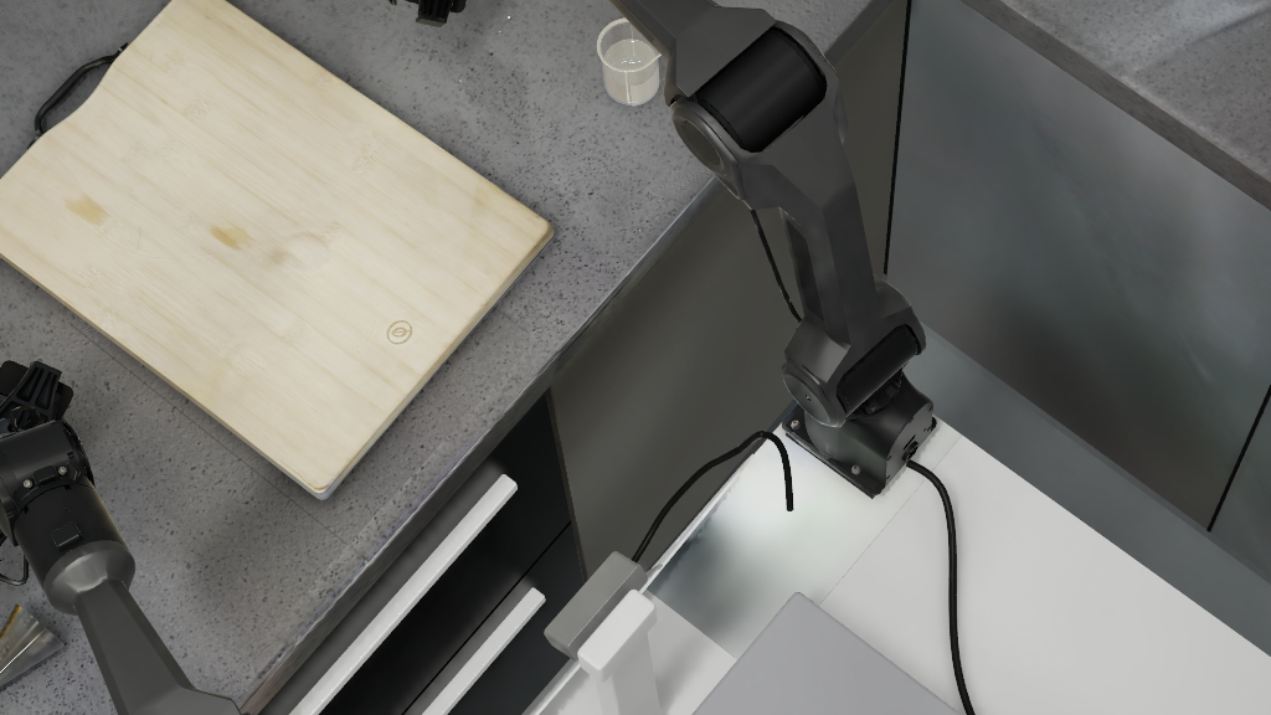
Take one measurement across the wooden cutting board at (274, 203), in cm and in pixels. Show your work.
True span ~ 27.6 cm
Edge pixels: (149, 368), (359, 92)
Span in the image = sqrt((359 - 149)**2 + (368 - 92)**2) = 347 px
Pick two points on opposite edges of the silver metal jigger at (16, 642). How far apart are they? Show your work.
True span ~ 3.7 cm
Edge pixels: (4, 623), (32, 666)
Span in the image = sqrt((32 - 4)**2 + (666 - 623)**2) = 51 px
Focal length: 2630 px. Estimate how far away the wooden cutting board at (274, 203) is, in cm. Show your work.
Depth = focal length * true span / span in the image = 2630 * 27.6 / 347 = 209.2 cm
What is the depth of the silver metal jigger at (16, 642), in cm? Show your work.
Depth = focal length * true span / span in the image = 2630 * 3.7 / 51 = 190.8 cm
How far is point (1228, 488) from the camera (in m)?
2.564
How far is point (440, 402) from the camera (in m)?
1.986
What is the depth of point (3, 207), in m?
2.049
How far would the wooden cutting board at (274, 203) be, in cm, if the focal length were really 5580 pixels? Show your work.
Depth = focal length * true span / span in the image = 5580 * 27.6 / 347 = 443.8 cm
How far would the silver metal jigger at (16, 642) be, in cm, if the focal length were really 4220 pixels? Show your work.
Depth = focal length * true span / span in the image = 4220 * 3.7 / 51 = 306.2 cm
